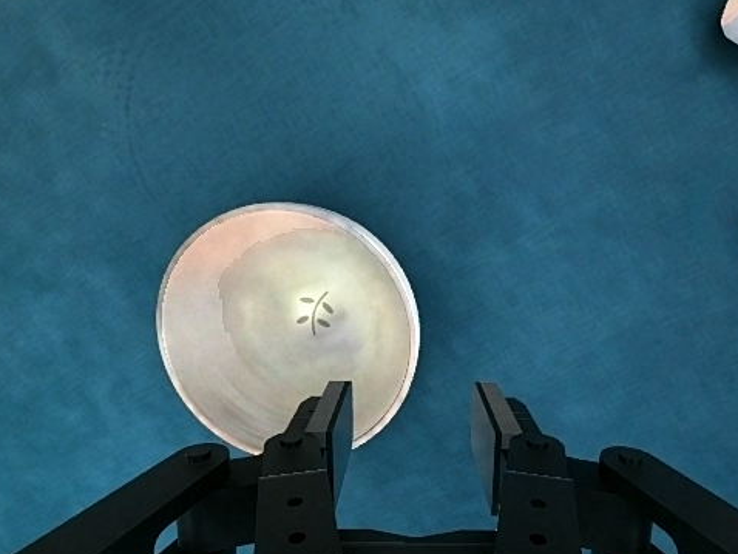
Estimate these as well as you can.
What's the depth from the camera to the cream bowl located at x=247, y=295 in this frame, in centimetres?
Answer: 26.5
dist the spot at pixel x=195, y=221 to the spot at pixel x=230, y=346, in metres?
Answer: 0.070
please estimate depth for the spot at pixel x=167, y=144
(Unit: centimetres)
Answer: 27.4
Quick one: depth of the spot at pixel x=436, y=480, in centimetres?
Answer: 27.7
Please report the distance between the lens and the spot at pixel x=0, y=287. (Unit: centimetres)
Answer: 30.9
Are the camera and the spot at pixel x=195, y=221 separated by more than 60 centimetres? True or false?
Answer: false
